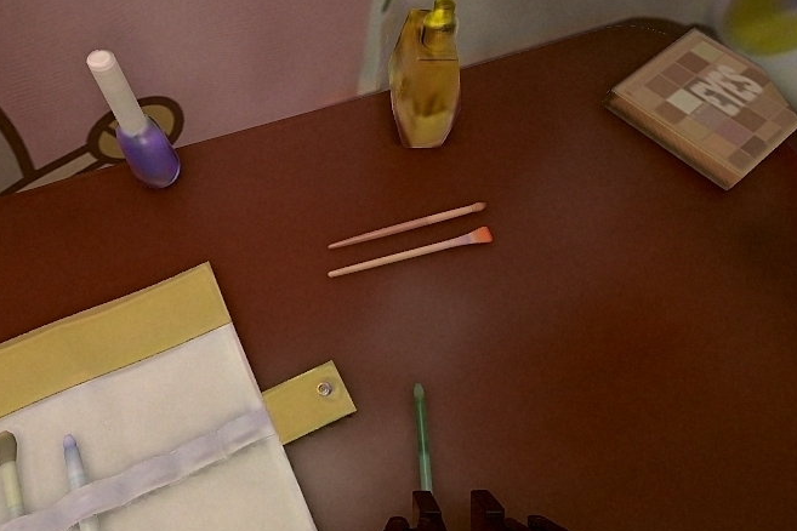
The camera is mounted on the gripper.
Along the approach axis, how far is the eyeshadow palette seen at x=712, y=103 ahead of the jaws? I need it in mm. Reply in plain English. The approach-axis offset between the TCP and the eyeshadow palette seen at x=712, y=103 is 140 mm.
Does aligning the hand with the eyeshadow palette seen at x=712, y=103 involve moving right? Yes
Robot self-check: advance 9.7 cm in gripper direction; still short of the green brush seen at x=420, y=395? No
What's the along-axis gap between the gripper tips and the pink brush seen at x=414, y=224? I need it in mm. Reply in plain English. In the gripper's forward direction, the gap from the tips to the pink brush seen at x=414, y=224 measures 109 mm.
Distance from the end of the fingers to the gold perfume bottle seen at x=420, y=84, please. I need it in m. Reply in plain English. The separation between the fingertips and the gold perfume bottle seen at x=420, y=84 measures 0.241 m.
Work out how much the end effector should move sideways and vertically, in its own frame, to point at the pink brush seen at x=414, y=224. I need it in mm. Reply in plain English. To line the gripper up with the pink brush seen at x=414, y=224 in its own frame, it should move 3 mm right and 138 mm up.
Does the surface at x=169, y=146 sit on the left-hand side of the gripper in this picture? Yes
